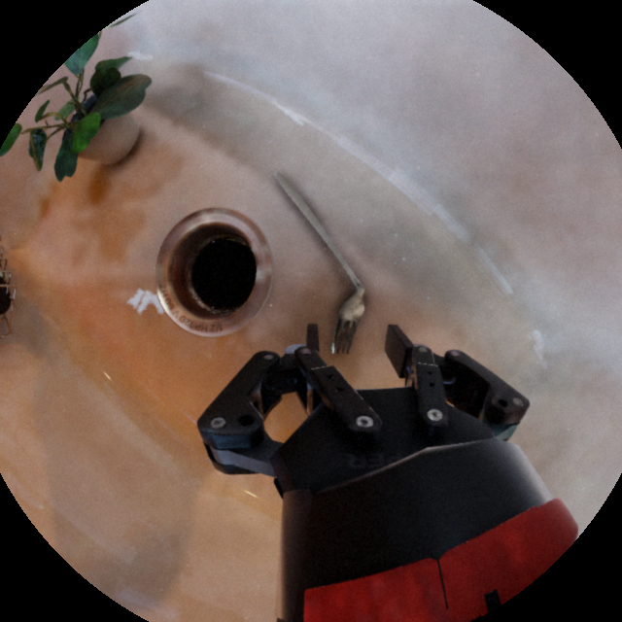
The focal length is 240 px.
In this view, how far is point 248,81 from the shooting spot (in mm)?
151

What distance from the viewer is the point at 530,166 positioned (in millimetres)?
81

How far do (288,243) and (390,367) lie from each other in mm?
138

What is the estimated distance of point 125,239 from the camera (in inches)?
7.35

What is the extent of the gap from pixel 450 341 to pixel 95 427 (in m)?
0.345

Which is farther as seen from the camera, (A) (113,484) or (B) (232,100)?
(B) (232,100)

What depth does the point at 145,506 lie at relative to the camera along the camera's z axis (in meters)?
0.119

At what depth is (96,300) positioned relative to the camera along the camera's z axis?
0.623ft

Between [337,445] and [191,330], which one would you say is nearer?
[337,445]

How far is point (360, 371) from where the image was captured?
0.201 metres

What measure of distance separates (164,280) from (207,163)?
0.116 metres

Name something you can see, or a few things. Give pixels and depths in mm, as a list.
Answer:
- fork (351, 306): 185 mm
- green plant (113, 135): 131 mm

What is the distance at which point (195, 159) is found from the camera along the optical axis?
0.181 m

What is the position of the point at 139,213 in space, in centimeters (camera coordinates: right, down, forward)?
(-17.1, -9.7, 18.5)

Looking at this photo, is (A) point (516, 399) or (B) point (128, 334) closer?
(A) point (516, 399)

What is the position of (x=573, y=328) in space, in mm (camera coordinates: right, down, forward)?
(250, 16, 130)

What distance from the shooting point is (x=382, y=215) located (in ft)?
0.611

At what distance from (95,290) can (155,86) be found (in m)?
0.259
